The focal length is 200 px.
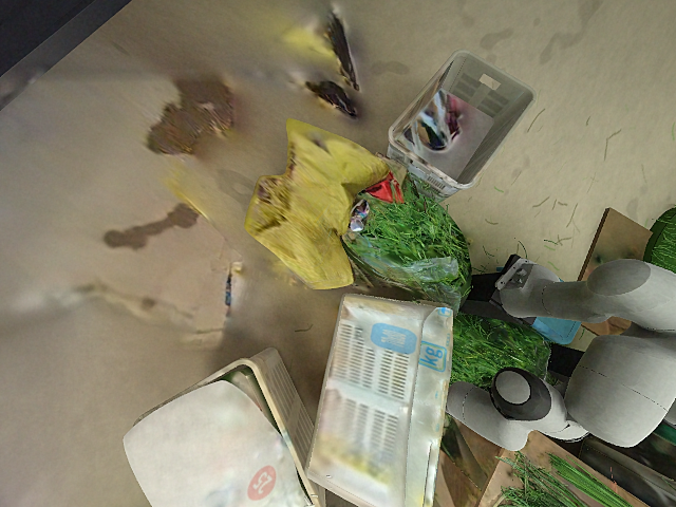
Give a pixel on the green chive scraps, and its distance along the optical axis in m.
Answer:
(411, 238), 0.849 m

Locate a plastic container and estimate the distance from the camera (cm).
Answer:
(430, 388), 58.2 cm

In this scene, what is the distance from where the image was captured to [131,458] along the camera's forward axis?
0.611 meters

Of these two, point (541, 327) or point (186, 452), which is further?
point (541, 327)

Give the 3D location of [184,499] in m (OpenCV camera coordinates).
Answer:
(-0.455, 0.727, 0.584)

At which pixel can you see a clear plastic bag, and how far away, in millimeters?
(440, 262), 768 millimeters

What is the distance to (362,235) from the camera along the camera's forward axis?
88.8 cm

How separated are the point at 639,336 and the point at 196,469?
118.3 centimetres

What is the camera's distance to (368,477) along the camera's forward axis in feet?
1.911

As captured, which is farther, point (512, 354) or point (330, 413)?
point (512, 354)

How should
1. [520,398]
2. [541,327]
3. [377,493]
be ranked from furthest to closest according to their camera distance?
[541,327] > [377,493] > [520,398]

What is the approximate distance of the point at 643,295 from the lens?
14.74 inches

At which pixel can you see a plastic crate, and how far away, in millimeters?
(357, 420), 619 millimeters

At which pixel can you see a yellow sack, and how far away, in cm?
[316,187], 88.1 cm

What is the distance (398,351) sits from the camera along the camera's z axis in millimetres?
634

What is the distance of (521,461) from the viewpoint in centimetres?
65.5

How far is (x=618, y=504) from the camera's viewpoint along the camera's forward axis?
62.3 centimetres

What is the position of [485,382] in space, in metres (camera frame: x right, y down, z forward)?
(0.701, 0.616, 0.939)

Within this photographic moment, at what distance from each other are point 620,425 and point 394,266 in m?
0.592

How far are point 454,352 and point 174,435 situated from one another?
1.171 m

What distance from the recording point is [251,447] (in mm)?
626

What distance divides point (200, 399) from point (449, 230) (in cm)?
112.2
